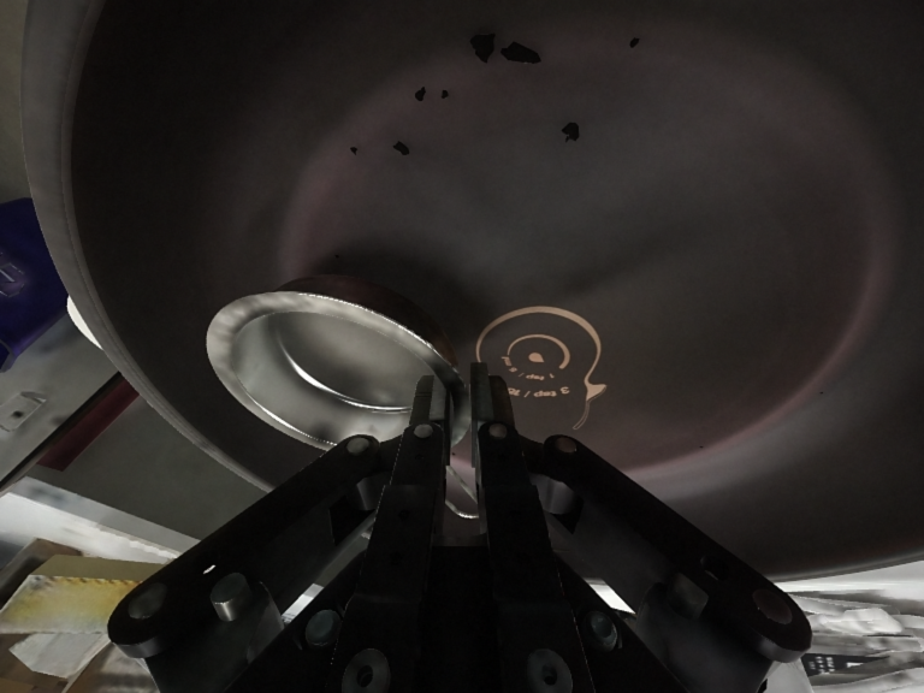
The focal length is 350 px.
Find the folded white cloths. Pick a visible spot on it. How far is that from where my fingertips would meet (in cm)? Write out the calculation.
Where the fingertips would meet: at (460, 382), depth ≈ 14.8 cm
Folded white cloths: at (828, 629), depth ≈ 34.6 cm
Ahead = object depth - fingertip depth = 34.6 - 14.8 = 19.8 cm
Right of the fingertips ≈ 35.9 cm
Down from the fingertips ≈ 26.2 cm
Distance = √(ahead² + right² + down²) = √(19.8² + 35.9² + 26.2²) = 48.7 cm
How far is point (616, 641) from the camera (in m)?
0.06
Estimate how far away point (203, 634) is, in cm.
6.6
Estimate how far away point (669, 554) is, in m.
0.07
